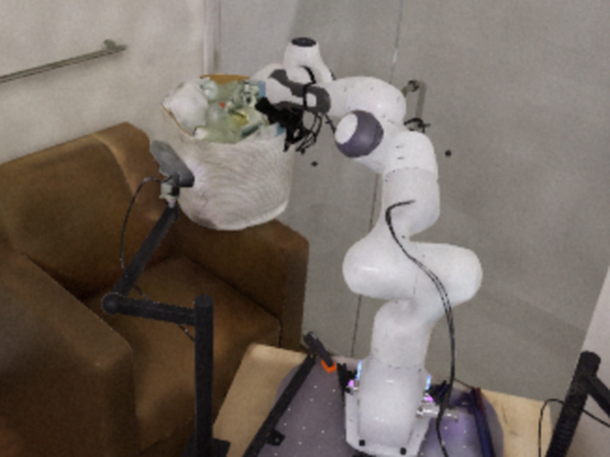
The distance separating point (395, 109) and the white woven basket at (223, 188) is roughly 2 feet.
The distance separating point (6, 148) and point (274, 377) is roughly 4 feet.
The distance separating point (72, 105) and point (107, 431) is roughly 3 feet.
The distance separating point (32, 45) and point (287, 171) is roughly 3 feet.
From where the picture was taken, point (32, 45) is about 7 feet away.
